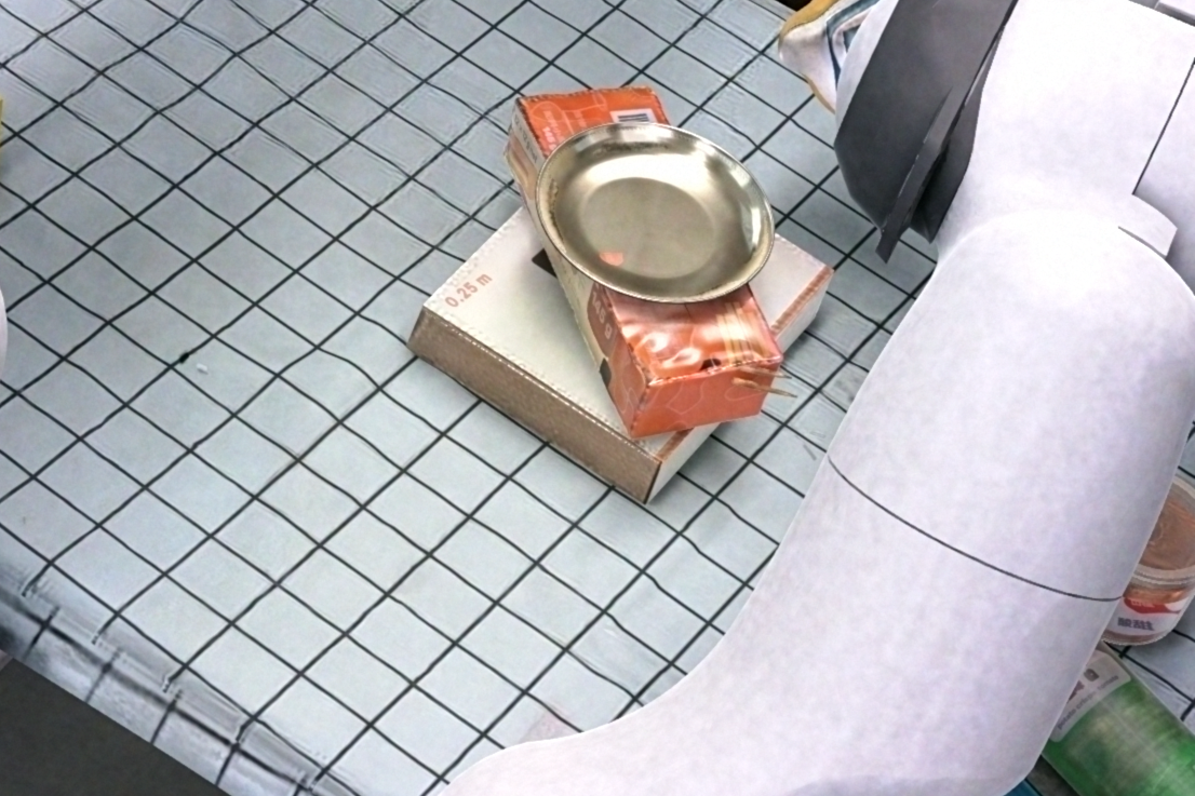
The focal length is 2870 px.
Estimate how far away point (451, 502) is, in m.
1.601
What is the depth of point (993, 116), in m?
0.977
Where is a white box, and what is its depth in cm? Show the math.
Position in the image: (505, 312)
Edge pixels: (458, 269), (669, 479)
Size in the image = √((669 - 458)² + (479 - 269)²) = 298 px
Real size ≈ 17.4 cm
Distance = focal length × real size / size in the image = 2870 × 17.4 / 298 = 167.6 cm
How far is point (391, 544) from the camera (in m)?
1.573
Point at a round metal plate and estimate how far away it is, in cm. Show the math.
Position in the image: (616, 174)
Edge pixels: (538, 173), (771, 251)
Size in the image = √((771 - 538)² + (251 - 173)²) = 246 px
Real size ≈ 13.8 cm
Distance = focal length × real size / size in the image = 2870 × 13.8 / 246 = 161.0 cm
